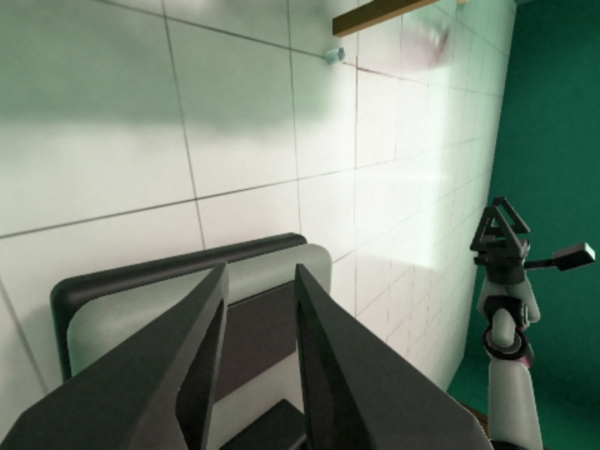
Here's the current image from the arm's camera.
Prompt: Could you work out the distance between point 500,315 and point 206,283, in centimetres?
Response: Approximately 58.1 cm.

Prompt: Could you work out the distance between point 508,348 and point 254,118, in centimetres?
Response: Approximately 64.5 cm.

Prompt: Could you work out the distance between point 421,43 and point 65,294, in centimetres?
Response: Approximately 145.7 cm.

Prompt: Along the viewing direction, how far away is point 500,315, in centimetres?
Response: Point 500,315 sits about 51.2 cm away.

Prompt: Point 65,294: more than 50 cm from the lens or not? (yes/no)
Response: No.

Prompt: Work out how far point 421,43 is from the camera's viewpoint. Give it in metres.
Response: Close to 1.200 m.

